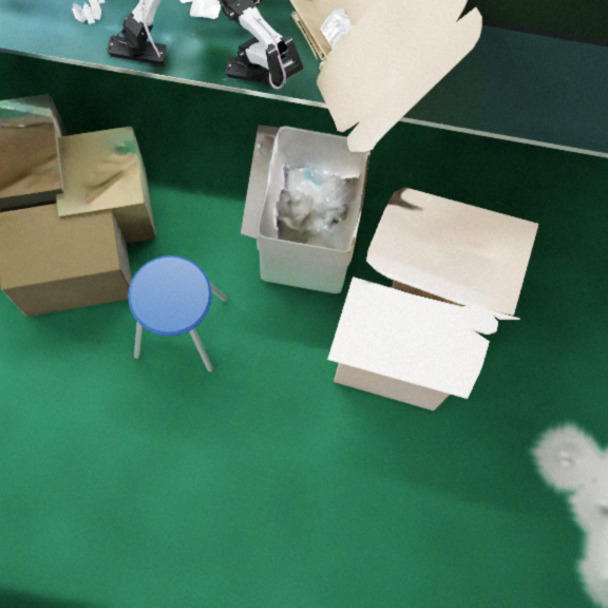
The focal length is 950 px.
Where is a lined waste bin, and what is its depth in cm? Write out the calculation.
Pixel: (310, 206)
Edge pixels: (246, 199), (359, 218)
Size in the image = sqrt((359 - 246)^2 + (218 - 199)^2) = 115 px
Actual size ≈ 42.3 cm
Depth = focal length * actual size / size in the image = 950 * 42.3 / 115 = 349.4 cm
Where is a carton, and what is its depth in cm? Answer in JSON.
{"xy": [50, 276], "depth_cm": 349.3}
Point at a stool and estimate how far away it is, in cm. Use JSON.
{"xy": [178, 298], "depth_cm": 339.6}
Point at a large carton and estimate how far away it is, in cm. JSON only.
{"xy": [6, 169], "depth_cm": 353.3}
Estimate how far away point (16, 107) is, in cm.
360.5
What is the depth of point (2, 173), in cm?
352.7
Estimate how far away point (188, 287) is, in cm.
340.8
